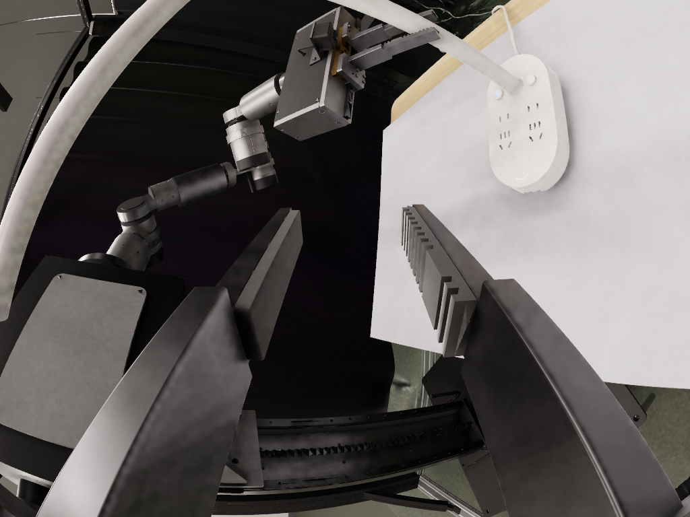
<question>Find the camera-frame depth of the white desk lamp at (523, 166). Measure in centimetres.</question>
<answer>Roughly 27.9 cm.</answer>
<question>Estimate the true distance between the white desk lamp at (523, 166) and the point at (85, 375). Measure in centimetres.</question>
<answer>Roughly 49.3 cm.</answer>
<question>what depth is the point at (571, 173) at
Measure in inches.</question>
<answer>Roughly 10.4 in.</answer>
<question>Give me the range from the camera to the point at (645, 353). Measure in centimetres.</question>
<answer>Roughly 16.6 cm.</answer>
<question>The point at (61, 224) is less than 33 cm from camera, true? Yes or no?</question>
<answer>No.</answer>
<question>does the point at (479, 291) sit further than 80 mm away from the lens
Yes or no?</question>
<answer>No.</answer>
